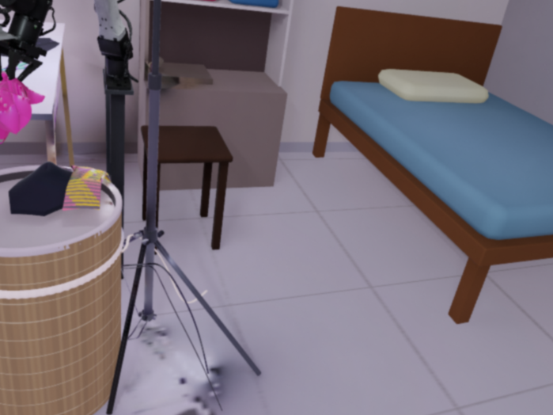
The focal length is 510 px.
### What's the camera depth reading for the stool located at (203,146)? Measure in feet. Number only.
7

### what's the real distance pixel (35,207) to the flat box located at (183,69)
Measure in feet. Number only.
5

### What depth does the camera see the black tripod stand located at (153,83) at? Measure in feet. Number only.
4

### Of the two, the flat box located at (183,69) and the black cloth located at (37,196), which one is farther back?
flat box

